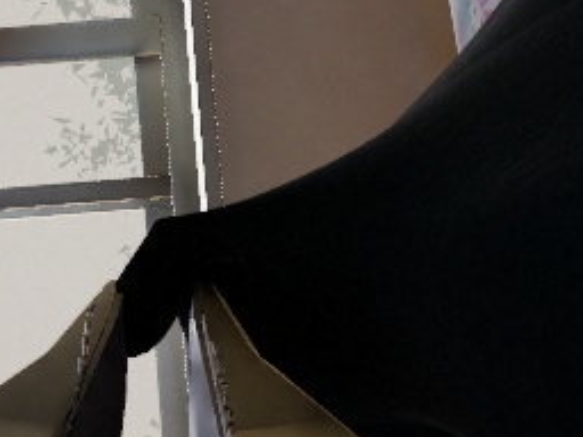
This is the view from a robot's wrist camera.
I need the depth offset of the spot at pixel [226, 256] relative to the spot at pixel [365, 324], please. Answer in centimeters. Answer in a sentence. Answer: The gap is 2.3 centimetres.
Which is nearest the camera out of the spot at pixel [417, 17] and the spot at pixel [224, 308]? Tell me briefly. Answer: The spot at pixel [224, 308], it seems.
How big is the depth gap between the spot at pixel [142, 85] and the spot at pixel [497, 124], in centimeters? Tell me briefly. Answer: Something like 145.2 centimetres.
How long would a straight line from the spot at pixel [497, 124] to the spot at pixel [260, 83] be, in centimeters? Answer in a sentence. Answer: My estimate is 127.9 centimetres.
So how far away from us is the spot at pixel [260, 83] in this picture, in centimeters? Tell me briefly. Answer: About 136.7 centimetres from the camera.
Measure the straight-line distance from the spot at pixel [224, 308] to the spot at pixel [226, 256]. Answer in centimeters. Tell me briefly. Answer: Around 0.8 centimetres.
